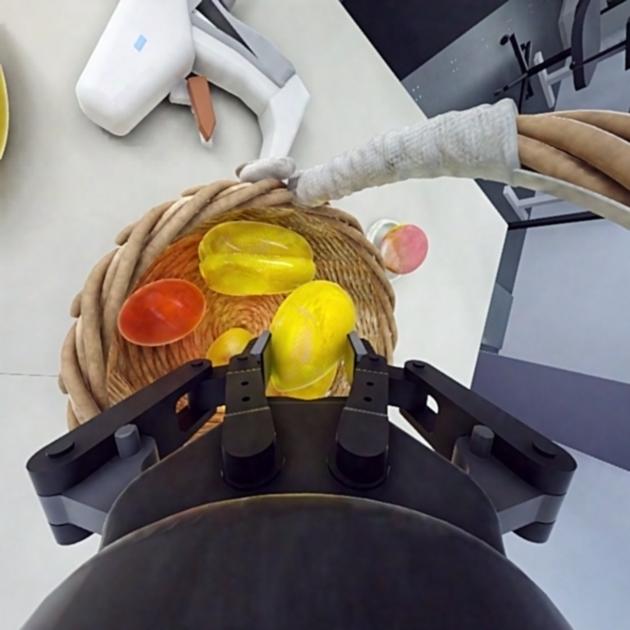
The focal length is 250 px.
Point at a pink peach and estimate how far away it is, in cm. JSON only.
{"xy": [404, 255], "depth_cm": 28.2}
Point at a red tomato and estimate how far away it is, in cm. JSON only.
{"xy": [143, 318], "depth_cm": 14.5}
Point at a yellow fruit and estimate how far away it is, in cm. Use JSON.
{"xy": [261, 259], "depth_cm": 16.9}
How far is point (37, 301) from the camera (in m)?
0.156
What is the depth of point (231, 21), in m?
0.171
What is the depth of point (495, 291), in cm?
157.6
